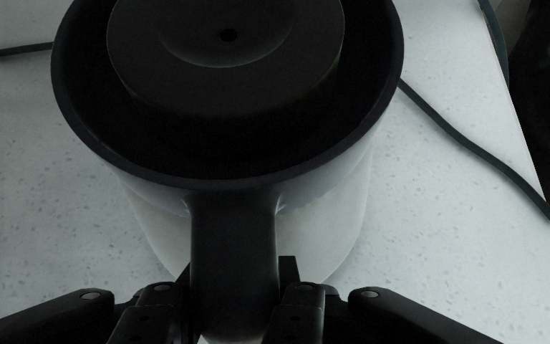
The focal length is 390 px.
Tell me the distance between the point at 72,34 and the point at 278,115. Use mm. 91 mm
Range to the point at 408,326, in mm? 93 mm
Please report the distance between the lens and the point at 6,13. Use mm. 398 mm
Quick check: how far is the point at 408,326 from the point at 6,13, in mm? 472 mm
Does the point at 72,34 sit beyond the 320 mm mark from the camera? (Y/N) N
How distant is the point at 289,3 from the point at 39,203, in mm? 263 mm
Quick one: the point at 95,188 nearer the lens than the point at 278,115? (Y/N) N
